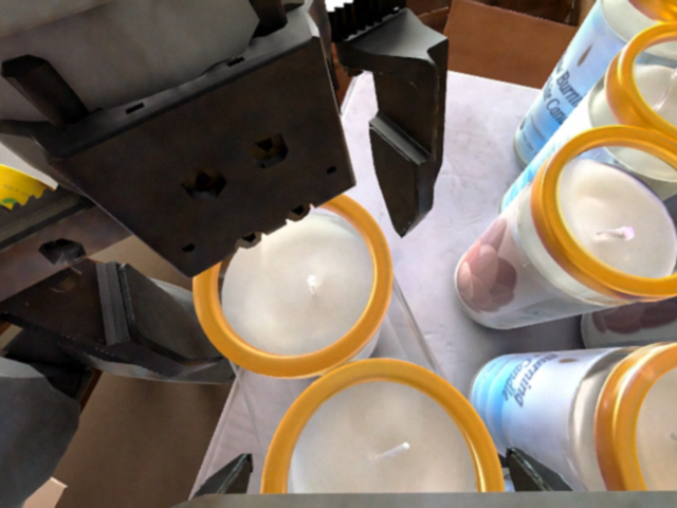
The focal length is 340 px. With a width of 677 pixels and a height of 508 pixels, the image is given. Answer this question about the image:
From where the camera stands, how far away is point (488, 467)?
0.306 ft

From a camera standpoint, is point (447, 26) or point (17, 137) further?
point (447, 26)

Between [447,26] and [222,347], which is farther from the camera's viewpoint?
[447,26]

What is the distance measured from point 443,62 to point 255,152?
0.060m

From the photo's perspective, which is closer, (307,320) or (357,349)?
(357,349)

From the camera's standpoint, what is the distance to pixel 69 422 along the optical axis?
0.309 metres

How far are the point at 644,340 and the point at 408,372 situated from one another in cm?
16.9

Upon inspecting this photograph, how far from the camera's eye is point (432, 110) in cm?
8.4

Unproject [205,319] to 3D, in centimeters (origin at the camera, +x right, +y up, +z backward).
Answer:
(-4.3, -2.1, -11.5)

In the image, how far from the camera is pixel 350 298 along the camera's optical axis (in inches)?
5.43

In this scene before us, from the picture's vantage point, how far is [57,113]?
0.041m

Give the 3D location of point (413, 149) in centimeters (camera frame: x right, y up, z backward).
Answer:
(2.3, 3.1, -10.0)

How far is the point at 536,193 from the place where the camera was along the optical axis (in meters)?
0.125

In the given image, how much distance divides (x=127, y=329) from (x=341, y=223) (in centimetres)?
8.6

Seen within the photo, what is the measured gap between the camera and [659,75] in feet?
0.525

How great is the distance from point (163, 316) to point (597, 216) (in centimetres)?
17.4

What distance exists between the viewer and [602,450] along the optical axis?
9.9cm

